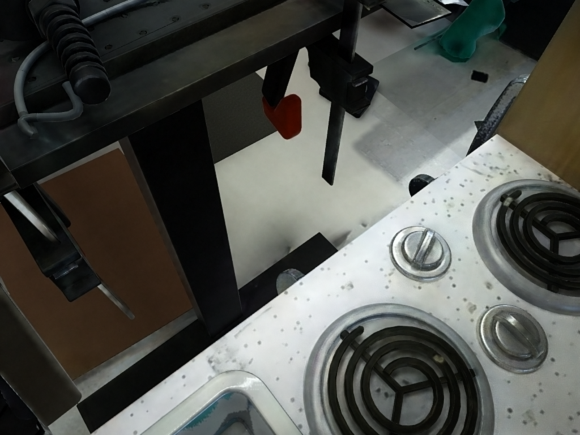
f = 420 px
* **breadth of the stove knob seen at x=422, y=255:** 3.5 cm
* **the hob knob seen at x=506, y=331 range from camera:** 32.5 cm
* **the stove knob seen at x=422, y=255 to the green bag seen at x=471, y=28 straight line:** 129.3 cm
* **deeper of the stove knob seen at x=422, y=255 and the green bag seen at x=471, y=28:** the green bag
